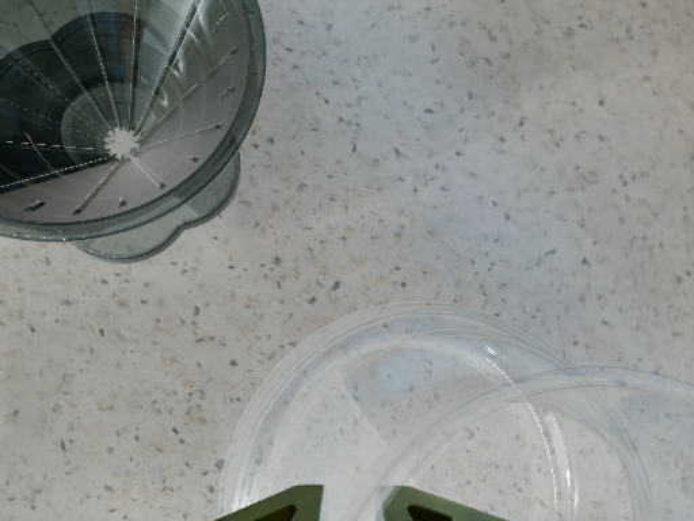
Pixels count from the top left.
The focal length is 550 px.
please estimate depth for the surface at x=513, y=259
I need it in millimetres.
About 252 millimetres from the camera.
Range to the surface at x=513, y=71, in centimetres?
Depth: 26.4 centimetres.
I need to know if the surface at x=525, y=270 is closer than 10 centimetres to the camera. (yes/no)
No
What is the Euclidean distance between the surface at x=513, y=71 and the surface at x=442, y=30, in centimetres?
Straight line: 3.9 centimetres.
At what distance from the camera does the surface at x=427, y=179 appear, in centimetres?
24.8 centimetres or so.
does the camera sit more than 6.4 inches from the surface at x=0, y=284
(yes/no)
Yes
